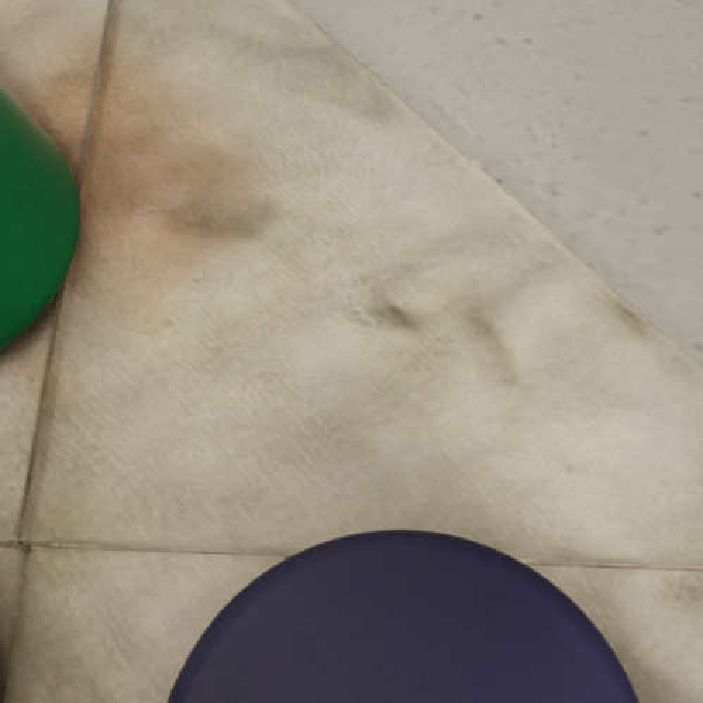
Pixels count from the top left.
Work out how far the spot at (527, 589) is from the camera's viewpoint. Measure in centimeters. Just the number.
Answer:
10.2
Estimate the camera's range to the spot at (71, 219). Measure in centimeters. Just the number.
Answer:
22.1
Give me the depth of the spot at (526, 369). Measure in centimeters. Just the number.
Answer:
22.0
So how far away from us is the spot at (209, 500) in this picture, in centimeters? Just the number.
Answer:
20.6
